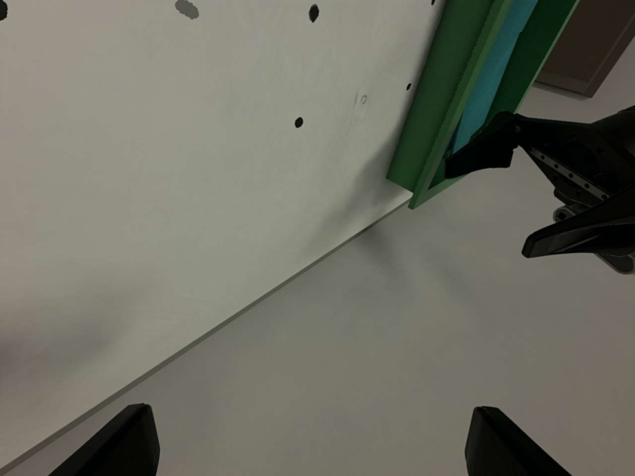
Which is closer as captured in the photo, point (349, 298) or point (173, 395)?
point (173, 395)

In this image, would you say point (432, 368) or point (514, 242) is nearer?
point (432, 368)

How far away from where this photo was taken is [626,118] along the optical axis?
233mm

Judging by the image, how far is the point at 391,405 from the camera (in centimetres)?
28.9

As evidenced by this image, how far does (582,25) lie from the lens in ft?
4.044

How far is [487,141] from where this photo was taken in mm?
278

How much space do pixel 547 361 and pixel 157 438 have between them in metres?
0.411

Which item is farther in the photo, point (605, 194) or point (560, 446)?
point (560, 446)

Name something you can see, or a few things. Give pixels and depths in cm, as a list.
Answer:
- tub (463, 29): 29.2 cm

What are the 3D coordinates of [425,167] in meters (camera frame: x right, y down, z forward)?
(0.127, -0.083, 0.355)

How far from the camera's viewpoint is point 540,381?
326mm

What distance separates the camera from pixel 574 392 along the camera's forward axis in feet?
1.054

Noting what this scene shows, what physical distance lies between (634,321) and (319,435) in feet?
1.484

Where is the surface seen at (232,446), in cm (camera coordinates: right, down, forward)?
(-7.0, 17.2, 24.9)

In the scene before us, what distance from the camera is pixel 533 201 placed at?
61.9 cm

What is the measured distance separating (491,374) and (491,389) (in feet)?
0.056

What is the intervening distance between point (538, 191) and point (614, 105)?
3.624 feet

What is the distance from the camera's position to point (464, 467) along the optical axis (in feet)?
0.848
